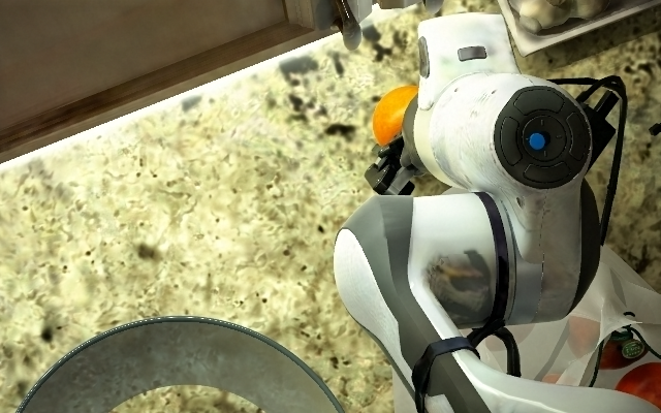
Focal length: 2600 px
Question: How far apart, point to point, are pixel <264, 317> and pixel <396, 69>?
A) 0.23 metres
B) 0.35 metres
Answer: A) 0.23 metres

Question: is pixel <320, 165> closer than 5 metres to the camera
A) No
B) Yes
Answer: B) Yes

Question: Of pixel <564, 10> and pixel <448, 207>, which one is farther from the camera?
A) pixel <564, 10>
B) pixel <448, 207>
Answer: A) pixel <564, 10>

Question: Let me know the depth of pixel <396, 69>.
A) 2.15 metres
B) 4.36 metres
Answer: A) 2.15 metres

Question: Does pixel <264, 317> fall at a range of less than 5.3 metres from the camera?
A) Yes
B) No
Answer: A) Yes

